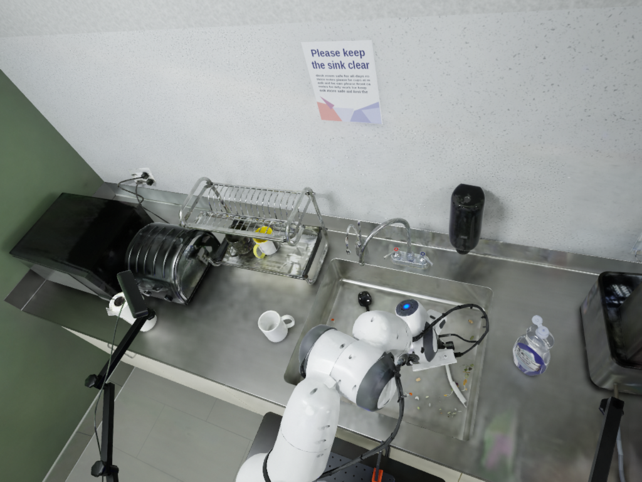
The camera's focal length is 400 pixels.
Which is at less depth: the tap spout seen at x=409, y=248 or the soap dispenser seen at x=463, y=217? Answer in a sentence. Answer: In the depth comparison of the tap spout seen at x=409, y=248 and the soap dispenser seen at x=463, y=217, the closer one is the soap dispenser.
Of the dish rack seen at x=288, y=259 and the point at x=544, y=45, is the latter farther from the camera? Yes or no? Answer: no
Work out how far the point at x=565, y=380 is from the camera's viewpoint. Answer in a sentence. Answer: The distance between the lens and the point at x=565, y=380 is 1.21 m.
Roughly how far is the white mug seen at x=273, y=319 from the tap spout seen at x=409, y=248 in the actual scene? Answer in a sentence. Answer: The Euclidean distance from the white mug seen at x=273, y=319 to the tap spout seen at x=409, y=248 measures 0.58 m.
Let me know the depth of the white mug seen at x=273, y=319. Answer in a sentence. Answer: The white mug seen at x=273, y=319 has a depth from the camera of 1.52 m.
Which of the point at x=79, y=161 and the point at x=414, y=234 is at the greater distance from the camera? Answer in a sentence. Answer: Of the pair the point at x=79, y=161 and the point at x=414, y=234, the one farther out is the point at x=79, y=161.
